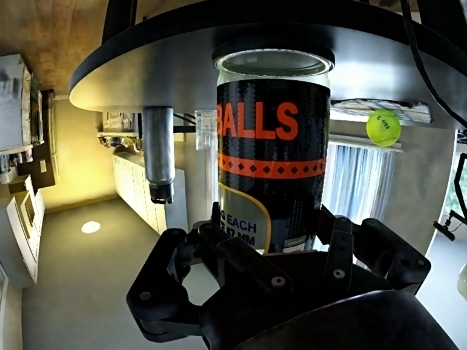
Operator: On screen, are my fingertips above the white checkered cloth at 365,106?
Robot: No.
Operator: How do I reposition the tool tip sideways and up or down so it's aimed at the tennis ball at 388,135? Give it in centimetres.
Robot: 23.2 cm right, 6.6 cm up.
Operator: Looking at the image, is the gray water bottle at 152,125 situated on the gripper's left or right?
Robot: Left.
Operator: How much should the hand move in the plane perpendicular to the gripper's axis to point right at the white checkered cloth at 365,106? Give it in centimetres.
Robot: 21.5 cm right, 11.1 cm up.
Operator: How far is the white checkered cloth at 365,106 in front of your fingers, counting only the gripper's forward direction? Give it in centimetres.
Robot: 16.2 cm.
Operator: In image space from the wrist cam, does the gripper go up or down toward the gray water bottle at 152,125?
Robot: Up.
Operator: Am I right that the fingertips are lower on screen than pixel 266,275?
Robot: No.
